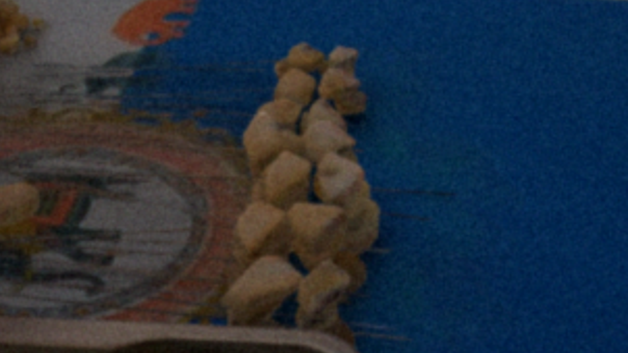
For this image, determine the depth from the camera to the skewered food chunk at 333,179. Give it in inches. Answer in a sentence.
In camera coordinates, the skewered food chunk at 333,179 has a depth of 30.6 inches.

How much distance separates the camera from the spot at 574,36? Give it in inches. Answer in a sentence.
The estimated depth of the spot at 574,36 from the camera is 40.3 inches.

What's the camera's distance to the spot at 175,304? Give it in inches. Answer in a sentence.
Relative to the camera, the spot at 175,304 sits at a depth of 30.6 inches.

